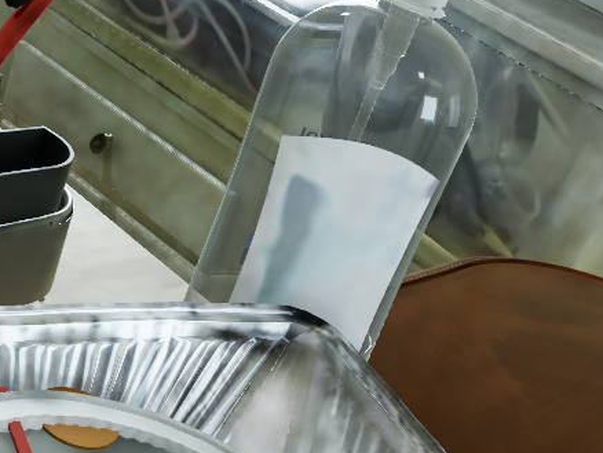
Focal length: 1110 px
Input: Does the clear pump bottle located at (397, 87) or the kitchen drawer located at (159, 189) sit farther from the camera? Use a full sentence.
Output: In this photo, of the clear pump bottle located at (397, 87) and the kitchen drawer located at (159, 189), the more distant one is the kitchen drawer.
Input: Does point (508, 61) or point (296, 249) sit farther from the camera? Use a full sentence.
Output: In this photo, of point (508, 61) and point (296, 249), the more distant one is point (508, 61).
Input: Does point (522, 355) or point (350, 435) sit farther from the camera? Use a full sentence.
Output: In this photo, of point (522, 355) and point (350, 435), the more distant one is point (522, 355).
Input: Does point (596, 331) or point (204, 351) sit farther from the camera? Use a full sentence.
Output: In this photo, of point (596, 331) and point (204, 351), the more distant one is point (596, 331).
